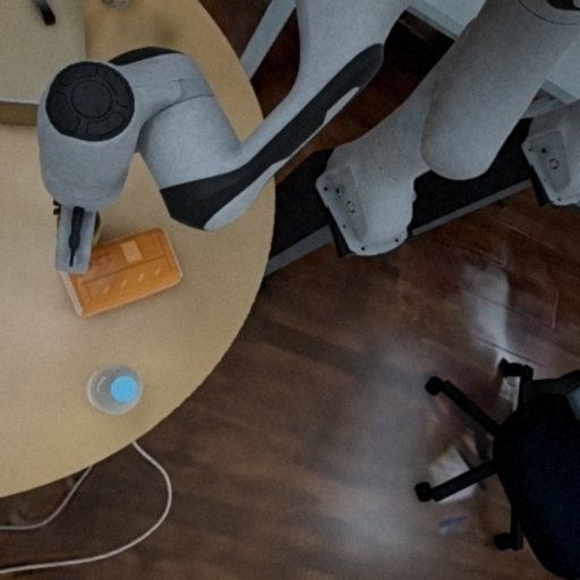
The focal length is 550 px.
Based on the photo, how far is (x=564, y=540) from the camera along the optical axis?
4.901ft

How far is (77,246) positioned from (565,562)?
1548 mm

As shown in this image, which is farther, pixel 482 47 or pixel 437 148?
pixel 437 148

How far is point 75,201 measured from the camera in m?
0.573

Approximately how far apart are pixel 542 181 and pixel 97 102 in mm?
1091

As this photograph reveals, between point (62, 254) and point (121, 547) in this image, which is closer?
point (62, 254)

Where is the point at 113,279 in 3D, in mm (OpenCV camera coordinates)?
(-263, -16, 821)

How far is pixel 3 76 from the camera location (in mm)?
797

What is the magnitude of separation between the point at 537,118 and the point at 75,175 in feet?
3.699

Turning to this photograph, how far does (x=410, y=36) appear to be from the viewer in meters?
2.128

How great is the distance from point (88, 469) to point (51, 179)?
1170 millimetres

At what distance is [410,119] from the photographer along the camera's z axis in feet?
2.768

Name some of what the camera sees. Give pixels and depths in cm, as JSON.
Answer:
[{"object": "office chair", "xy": [540, 468], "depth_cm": 149.9}, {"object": "orange tissue pack", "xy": [152, 270], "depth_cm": 84.7}]

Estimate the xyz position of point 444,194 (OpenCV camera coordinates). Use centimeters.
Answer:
(43.7, -27.1, 155.3)

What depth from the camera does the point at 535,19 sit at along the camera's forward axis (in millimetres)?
573

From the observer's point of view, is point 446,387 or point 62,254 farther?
point 446,387

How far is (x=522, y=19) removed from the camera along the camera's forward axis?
581 millimetres

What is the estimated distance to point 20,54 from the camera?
2.660 feet
